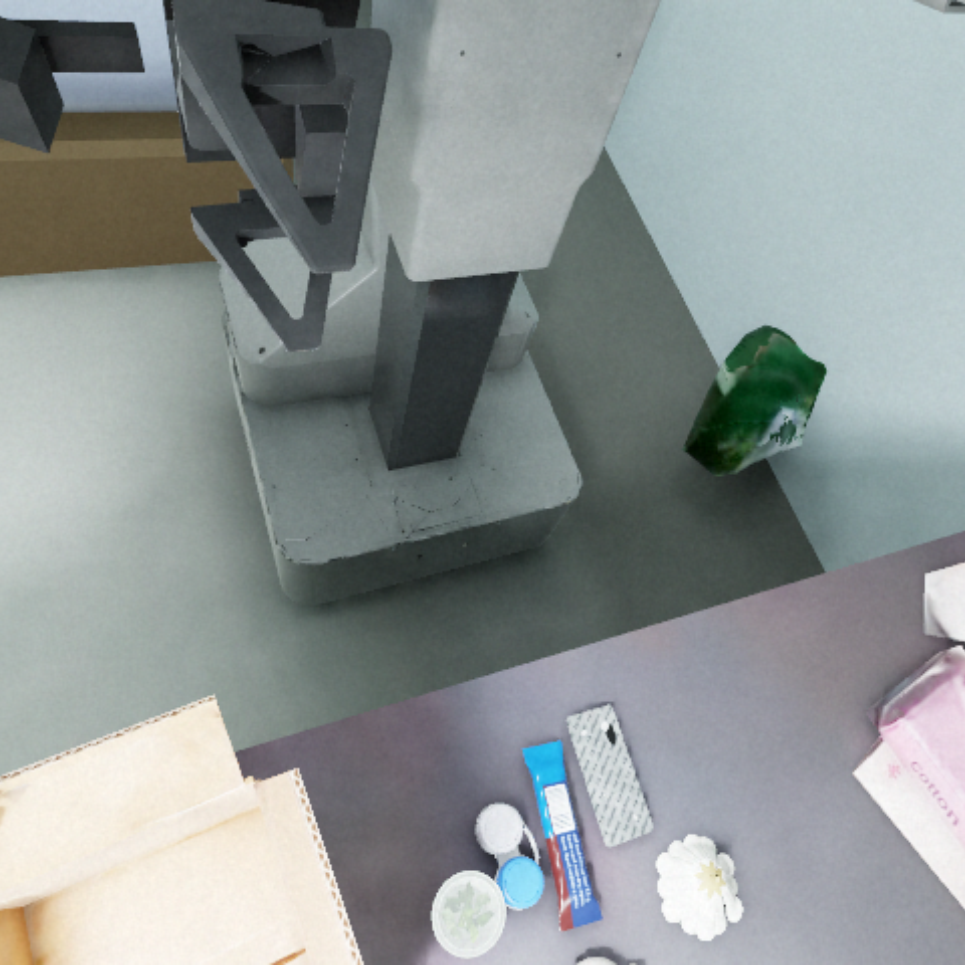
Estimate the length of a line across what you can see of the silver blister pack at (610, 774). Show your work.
True span: about 3.8 cm
Edges: (585, 783), (633, 767)
Span in pixels = sqrt((633 - 585)^2 + (783 - 767)^2) = 51 px
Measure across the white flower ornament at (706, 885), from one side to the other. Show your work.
True span: about 5.3 cm
Edges: (661, 895), (735, 880)
Span in pixels = sqrt((735 - 661)^2 + (895 - 880)^2) = 76 px
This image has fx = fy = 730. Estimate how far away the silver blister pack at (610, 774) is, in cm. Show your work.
Distance from the camera = focal length * true span / span in pixels = 730 * 3.8 / 51 = 54.4 cm
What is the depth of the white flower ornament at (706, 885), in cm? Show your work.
Distance from the camera = focal length * true span / span in pixels = 730 * 5.3 / 76 = 50.9 cm
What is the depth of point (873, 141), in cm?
125.7
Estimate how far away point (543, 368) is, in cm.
162.4
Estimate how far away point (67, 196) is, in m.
1.279
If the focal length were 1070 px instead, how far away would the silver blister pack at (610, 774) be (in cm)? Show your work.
Distance from the camera = focal length * true span / span in pixels = 1070 * 3.8 / 51 = 79.7 cm
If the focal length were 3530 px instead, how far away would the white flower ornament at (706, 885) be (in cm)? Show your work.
Distance from the camera = focal length * true span / span in pixels = 3530 * 5.3 / 76 = 246.2 cm
